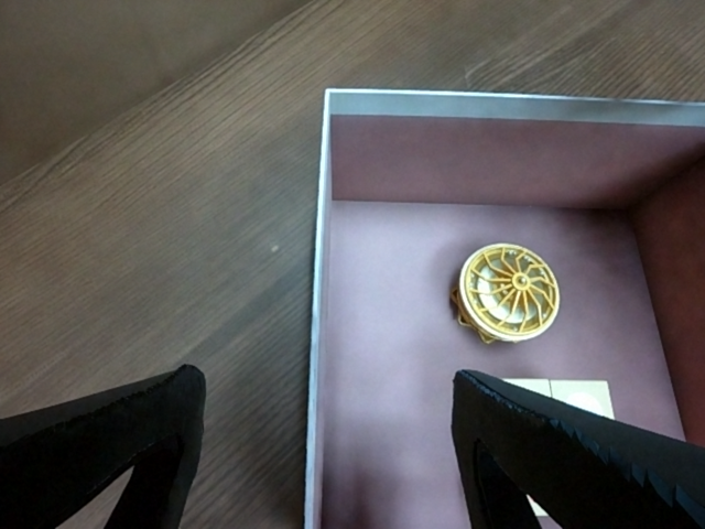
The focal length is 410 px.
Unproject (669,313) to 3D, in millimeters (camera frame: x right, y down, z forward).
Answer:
(172, 27, 223)

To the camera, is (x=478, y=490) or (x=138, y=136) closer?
(x=478, y=490)

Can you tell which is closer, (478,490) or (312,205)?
(478,490)

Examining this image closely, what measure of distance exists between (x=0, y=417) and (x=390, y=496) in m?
0.196

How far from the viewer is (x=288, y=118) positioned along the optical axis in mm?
274

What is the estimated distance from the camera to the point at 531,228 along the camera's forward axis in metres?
0.250

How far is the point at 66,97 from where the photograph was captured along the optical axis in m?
0.237

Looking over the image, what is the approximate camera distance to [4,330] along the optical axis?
219 mm

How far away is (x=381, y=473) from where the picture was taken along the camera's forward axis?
20.0 centimetres

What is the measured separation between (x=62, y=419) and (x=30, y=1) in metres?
0.238

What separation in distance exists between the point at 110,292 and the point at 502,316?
211 mm

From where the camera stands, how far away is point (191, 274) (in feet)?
0.767

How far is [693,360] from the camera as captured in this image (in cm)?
20.8

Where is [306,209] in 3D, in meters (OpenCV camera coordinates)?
(-0.028, -0.033, 0.251)

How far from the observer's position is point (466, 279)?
0.688 ft

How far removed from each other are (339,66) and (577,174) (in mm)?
174

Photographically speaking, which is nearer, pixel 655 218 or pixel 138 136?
pixel 655 218
